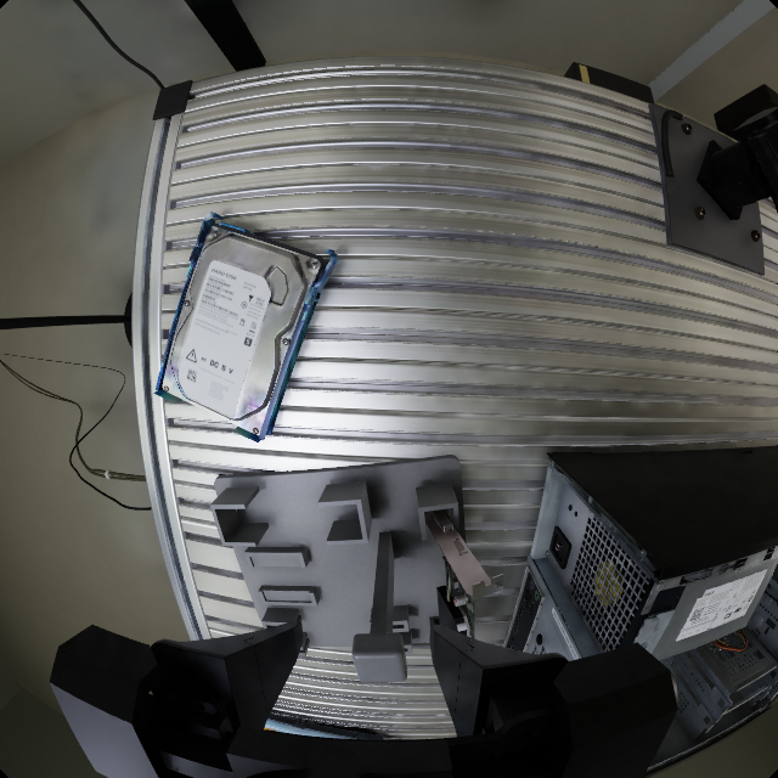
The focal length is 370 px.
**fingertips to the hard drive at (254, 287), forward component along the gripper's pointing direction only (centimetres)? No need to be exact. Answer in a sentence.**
In the gripper's forward direction, the gap from the tips to the hard drive measures 9 cm.

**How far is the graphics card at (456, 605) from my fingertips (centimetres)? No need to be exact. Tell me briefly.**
The graphics card lies roughly 13 cm from the fingertips.

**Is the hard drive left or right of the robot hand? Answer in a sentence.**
Compared with the jaws, the hard drive is off to the left.

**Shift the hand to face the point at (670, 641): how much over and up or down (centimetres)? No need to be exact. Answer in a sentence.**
To face the point at (670, 641) head-on, the hand should translate 19 cm to the right and 5 cm down.

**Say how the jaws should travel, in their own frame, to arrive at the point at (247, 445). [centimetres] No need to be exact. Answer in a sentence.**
Along the gripper's own axes, the point at (247, 445) is offset from the fingertips by 11 cm to the left, 8 cm up and 15 cm forward.

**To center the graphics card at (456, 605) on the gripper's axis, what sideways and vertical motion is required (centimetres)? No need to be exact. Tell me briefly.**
Move 6 cm to the right and 4 cm down.

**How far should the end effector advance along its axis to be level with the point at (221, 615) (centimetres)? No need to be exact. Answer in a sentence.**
Along where the gripper points, the separation between its tips and the point at (221, 615) is 20 cm.

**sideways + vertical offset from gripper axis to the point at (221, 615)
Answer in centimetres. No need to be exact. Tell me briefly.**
You'd move 18 cm to the left and 13 cm down.

